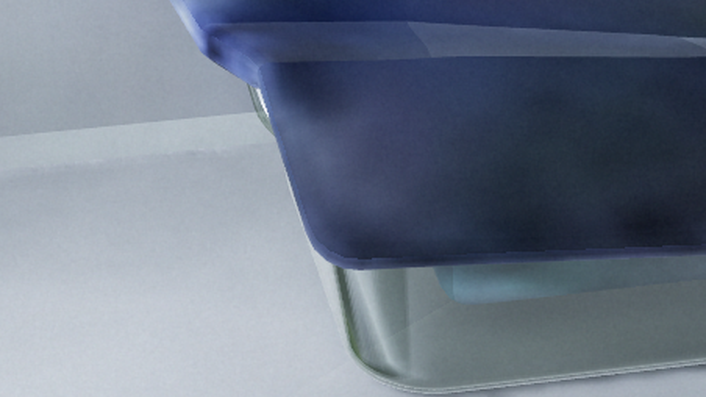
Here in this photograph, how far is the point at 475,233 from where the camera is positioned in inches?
17.81

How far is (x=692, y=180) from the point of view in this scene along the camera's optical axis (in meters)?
0.46

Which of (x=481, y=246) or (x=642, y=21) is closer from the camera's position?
(x=481, y=246)

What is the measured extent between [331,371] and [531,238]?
7.2cm

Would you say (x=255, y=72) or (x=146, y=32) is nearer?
(x=255, y=72)

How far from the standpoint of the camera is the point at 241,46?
18.72 inches

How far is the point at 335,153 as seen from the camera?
457mm

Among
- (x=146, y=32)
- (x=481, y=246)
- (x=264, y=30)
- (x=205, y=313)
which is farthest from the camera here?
(x=146, y=32)

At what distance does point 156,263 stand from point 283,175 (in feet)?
0.13

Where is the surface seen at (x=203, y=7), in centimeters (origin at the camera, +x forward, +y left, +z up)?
(50.0, 2.5, 3.2)

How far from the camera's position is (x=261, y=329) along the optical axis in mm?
525

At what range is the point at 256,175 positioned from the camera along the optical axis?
22.54 inches

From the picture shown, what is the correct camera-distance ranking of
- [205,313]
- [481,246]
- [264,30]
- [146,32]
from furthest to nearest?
[146,32] → [205,313] → [264,30] → [481,246]

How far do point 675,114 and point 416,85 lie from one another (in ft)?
0.13

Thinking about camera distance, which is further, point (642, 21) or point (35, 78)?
point (35, 78)

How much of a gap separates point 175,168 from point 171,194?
10 millimetres

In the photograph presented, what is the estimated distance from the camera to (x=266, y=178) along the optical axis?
57.2 centimetres

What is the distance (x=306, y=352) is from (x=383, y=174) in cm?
7.1

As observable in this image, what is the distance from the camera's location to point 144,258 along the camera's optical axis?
54.7 cm

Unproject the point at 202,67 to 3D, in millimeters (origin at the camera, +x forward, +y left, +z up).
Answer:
(579, 29, 25)

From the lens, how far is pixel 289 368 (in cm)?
51.5

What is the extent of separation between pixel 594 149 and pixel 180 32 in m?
0.14

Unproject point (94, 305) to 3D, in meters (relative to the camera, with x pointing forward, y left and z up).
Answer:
(0.533, 0.045, -0.019)
